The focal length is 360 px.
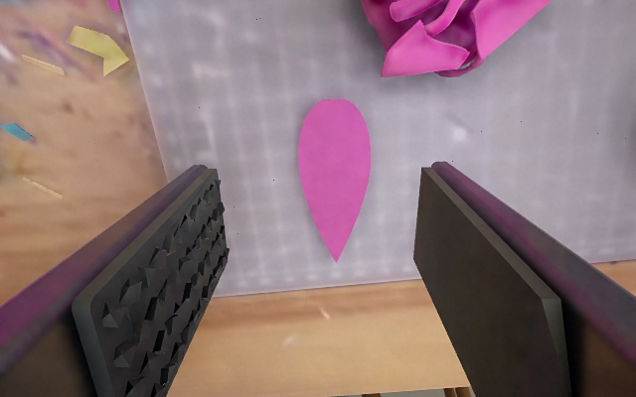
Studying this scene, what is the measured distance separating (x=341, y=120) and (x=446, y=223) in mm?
71

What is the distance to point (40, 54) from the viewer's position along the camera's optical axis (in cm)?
12.4

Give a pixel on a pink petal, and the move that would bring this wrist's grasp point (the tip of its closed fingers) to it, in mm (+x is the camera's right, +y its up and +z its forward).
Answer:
(342, 126), offset (8, 29, 40)

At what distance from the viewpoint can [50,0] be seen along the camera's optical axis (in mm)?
118

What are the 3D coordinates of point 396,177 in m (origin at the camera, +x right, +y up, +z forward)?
(0.030, 0.008, 0.137)

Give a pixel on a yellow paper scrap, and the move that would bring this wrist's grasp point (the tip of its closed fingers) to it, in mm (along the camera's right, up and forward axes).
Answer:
[98,48], offset (-74, 54, 33)

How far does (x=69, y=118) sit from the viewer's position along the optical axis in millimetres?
132

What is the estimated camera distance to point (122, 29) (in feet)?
0.40

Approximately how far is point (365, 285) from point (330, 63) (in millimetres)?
92

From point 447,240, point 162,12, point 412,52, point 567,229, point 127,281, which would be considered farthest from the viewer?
point 567,229

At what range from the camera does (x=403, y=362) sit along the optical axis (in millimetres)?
172

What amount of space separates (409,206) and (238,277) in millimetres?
77

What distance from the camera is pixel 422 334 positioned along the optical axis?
16.6cm

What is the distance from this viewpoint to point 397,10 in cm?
8.7

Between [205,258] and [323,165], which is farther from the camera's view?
[323,165]

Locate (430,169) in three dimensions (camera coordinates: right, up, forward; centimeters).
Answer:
(2.5, 0.7, 8.1)

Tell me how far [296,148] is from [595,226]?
0.403ft

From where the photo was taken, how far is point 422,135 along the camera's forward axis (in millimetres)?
132

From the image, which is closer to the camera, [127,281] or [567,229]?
[127,281]
